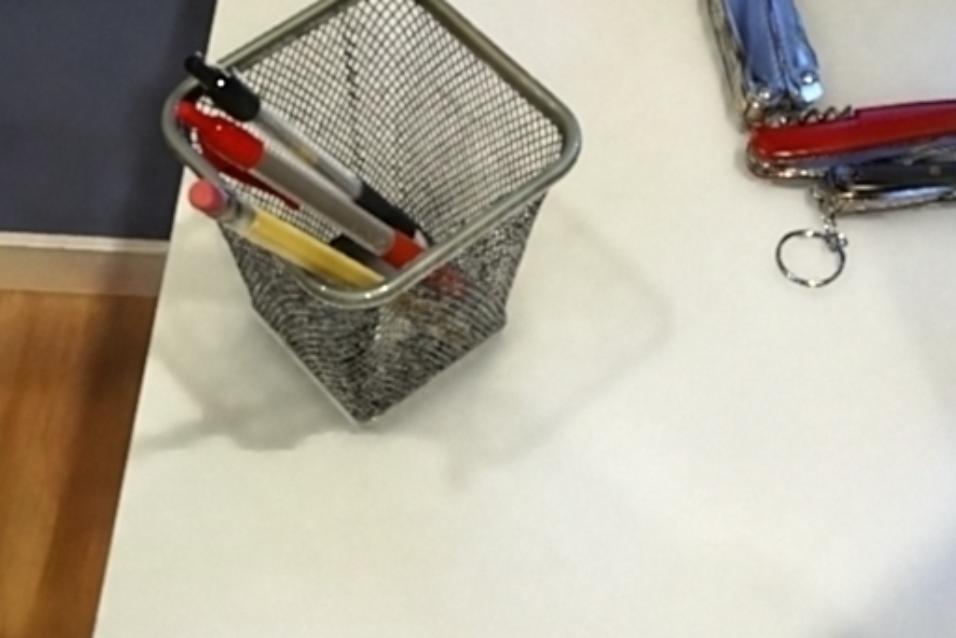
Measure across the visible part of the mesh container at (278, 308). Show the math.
Real span ≈ 13.3 cm
Opposite edges: (277, 26), (502, 335)
Apparent span = √((502 - 277)² + (335 - 26)²) = 382 px
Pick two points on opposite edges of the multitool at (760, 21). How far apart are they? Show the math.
Real span ≈ 3.4 cm
Opposite edges: (714, 34), (799, 11)
Apparent span = √((799 - 714)² + (34 - 11)²) = 88 px
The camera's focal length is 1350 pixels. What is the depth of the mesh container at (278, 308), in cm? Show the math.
Depth = focal length · real span / apparent span = 1350 · 13.3 / 382 = 47.0 cm
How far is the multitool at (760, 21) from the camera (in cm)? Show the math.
Depth = focal length · real span / apparent span = 1350 · 3.4 / 88 = 52.2 cm
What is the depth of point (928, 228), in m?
0.517
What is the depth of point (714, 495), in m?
0.465
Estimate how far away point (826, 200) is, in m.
0.516
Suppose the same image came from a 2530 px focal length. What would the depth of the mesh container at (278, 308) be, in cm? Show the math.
Depth = focal length · real span / apparent span = 2530 · 13.3 / 382 = 88.1 cm
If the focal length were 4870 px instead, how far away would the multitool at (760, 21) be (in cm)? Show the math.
Depth = focal length · real span / apparent span = 4870 · 3.4 / 88 = 188.2 cm
